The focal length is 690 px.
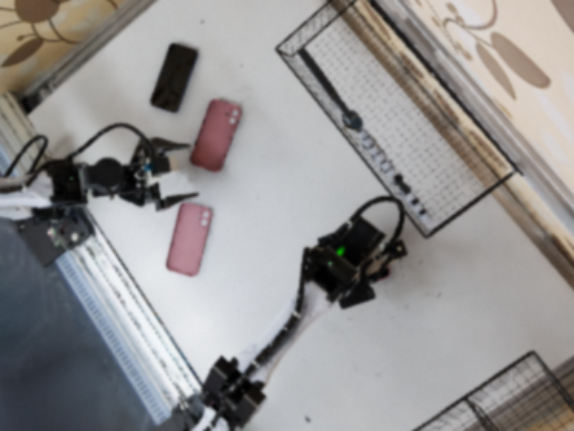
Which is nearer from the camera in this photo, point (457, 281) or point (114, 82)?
point (457, 281)

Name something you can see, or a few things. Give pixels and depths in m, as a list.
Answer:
- black phone (178, 81): 1.484 m
- black wire basket (516, 169): 0.902 m

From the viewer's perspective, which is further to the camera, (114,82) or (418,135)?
(114,82)

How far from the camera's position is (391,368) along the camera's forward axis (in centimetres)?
137.8

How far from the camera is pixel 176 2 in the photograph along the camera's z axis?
59.09 inches

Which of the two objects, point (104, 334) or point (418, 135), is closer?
point (418, 135)

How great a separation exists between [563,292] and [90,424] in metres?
1.001

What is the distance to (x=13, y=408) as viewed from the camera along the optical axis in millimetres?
1544

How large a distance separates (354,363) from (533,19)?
3.039ft

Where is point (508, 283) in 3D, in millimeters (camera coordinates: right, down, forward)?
(413, 126, 1339)

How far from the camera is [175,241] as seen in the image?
4.851ft

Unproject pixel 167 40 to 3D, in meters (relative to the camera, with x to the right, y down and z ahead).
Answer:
(-0.266, -0.387, 1.502)

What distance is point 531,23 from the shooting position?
1.973ft

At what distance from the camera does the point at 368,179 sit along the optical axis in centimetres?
140.0

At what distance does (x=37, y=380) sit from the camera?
5.032ft

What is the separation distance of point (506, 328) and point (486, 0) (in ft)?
2.695

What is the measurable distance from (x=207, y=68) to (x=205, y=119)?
0.113 meters

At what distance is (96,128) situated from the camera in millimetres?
1531
